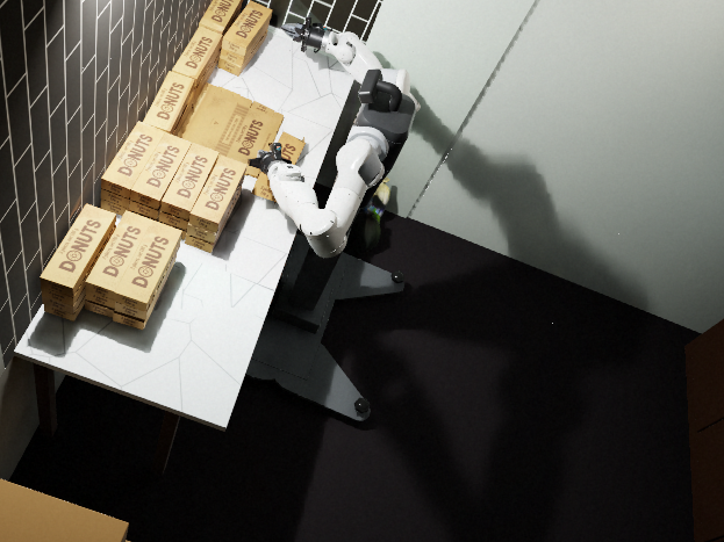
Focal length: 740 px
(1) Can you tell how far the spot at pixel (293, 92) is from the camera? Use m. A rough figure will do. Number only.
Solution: 3.0
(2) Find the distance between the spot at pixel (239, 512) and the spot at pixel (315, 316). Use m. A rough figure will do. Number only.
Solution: 0.9
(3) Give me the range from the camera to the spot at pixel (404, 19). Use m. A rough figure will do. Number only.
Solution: 2.9
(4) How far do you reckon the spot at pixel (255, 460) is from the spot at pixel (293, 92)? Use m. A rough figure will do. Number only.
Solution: 1.5
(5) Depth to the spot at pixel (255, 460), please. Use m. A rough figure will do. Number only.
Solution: 2.9
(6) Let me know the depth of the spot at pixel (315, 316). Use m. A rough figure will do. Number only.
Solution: 3.1
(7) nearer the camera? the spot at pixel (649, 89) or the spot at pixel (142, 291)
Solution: spot at pixel (142, 291)
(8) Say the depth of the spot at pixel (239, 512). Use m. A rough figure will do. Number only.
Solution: 2.7
